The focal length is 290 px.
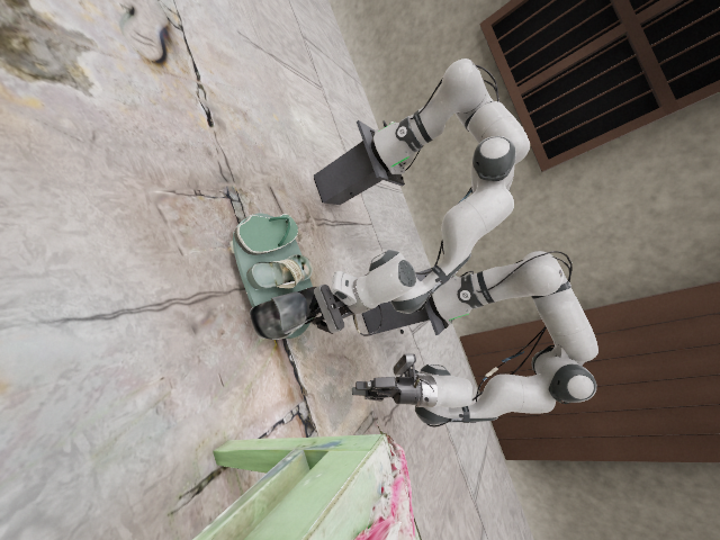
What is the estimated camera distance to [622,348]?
1.63 metres

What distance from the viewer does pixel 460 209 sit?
75.2 cm

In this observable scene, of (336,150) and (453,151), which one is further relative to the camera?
(453,151)

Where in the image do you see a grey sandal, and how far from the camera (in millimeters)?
(261, 280), 792 millimeters

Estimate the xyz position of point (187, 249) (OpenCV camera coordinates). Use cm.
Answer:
(-43.5, -5.2, 73.3)

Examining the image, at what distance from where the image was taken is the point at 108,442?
1.664 feet

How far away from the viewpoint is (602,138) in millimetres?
1568

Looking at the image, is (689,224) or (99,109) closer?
(99,109)

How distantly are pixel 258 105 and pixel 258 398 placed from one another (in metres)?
1.08

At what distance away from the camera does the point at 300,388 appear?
0.87 meters

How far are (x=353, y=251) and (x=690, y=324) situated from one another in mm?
1753

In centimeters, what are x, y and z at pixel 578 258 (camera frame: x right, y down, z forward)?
(128.5, -6.9, 171.1)

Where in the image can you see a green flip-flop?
(255, 230)

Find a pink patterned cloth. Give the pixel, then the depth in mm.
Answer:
(386,522), 348 mm

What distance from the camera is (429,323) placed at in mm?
1800

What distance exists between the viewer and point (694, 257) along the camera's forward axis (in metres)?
1.47

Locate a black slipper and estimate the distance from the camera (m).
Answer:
(288, 307), 0.786 m

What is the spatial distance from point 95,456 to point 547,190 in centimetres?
216.5

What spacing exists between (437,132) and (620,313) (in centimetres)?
151.3

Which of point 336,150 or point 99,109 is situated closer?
point 99,109

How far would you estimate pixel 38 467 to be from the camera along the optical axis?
0.44m
